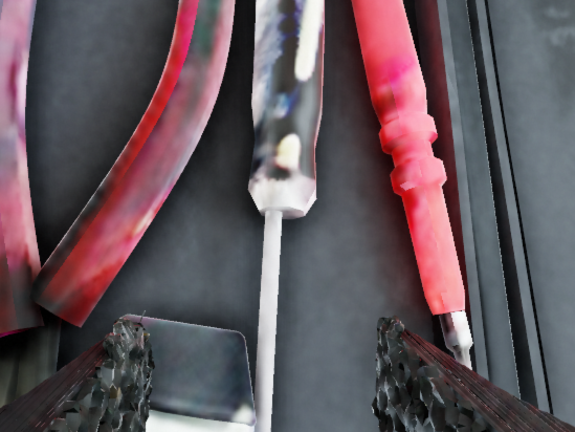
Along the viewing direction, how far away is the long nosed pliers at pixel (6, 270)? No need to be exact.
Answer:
~12 centimeters
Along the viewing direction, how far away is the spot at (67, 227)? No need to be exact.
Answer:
~14 centimeters
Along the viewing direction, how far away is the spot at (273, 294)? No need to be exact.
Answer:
~13 centimeters
